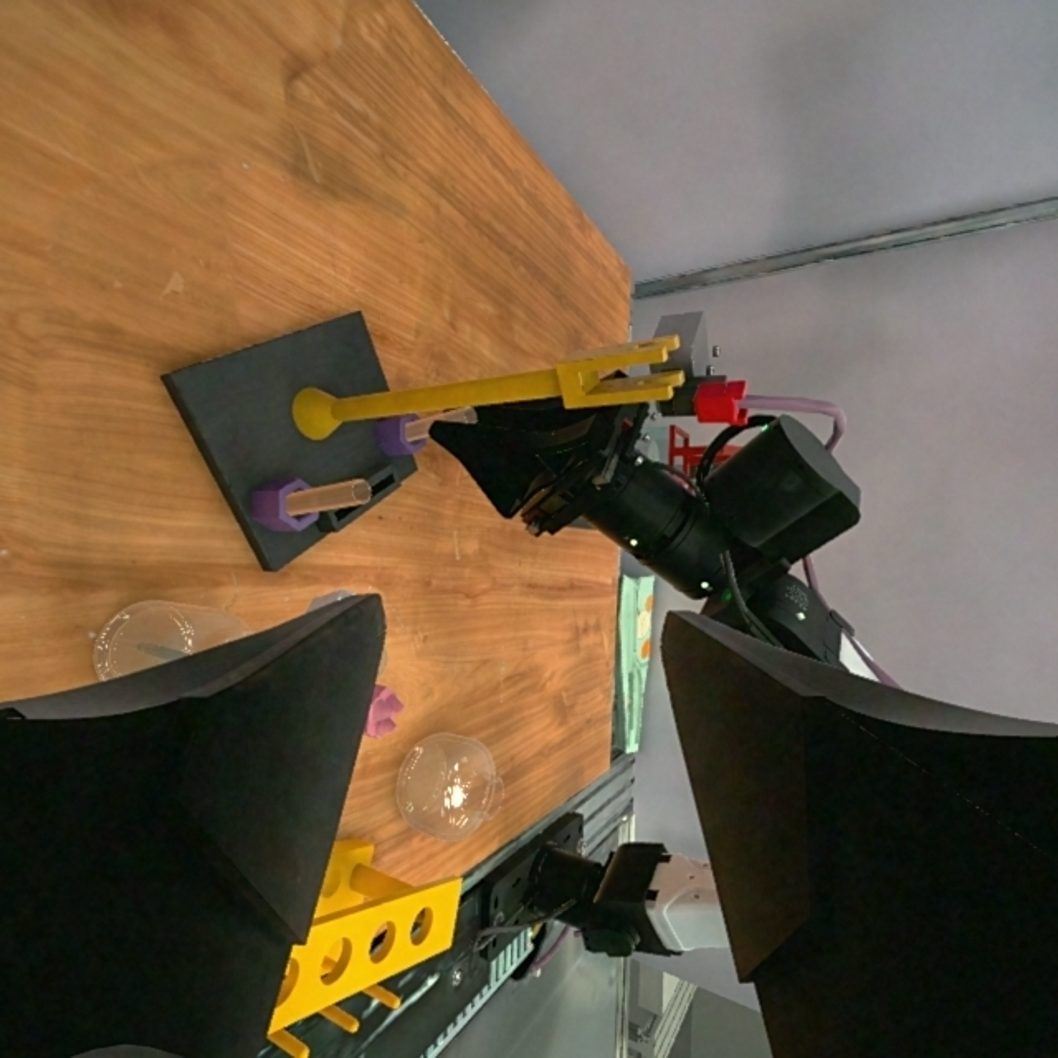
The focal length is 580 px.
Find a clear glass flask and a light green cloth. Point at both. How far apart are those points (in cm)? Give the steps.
Clear glass flask: at (450, 802), depth ≈ 41.9 cm
Light green cloth: at (630, 700), depth ≈ 86.0 cm
Offset across the image ≈ 21.5 cm
Depth offset = 86.0 - 41.9 = 44.1 cm
Total distance = √(offset across the image² + depth offset²) = √(21.5² + 44.1²) = 49.1 cm
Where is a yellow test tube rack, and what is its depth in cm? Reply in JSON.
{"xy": [349, 863], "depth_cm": 38.5}
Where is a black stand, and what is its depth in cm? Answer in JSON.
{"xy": [334, 432], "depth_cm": 37.7}
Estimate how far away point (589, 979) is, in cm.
75.7
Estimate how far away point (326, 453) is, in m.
0.371
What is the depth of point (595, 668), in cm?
76.8
